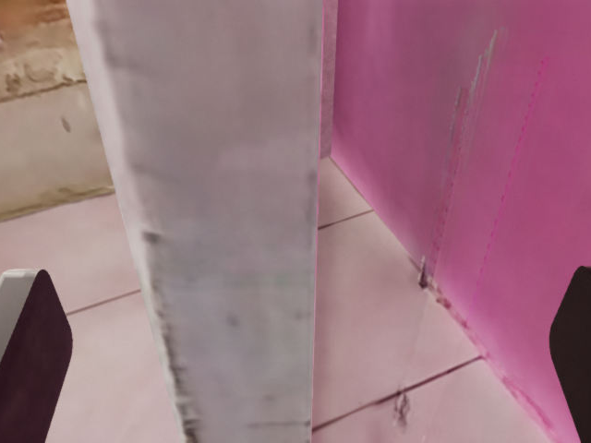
L/R of pixel x=245, y=79 w.r.t. gripper: Left
pixel x=211, y=209 horizontal side vs hand: Left
hand lateral shift for pixel x=246, y=438: Left by 0.017 meters
pixel x=211, y=209 offset from the jaw tips along pointing direction: 0.006 meters
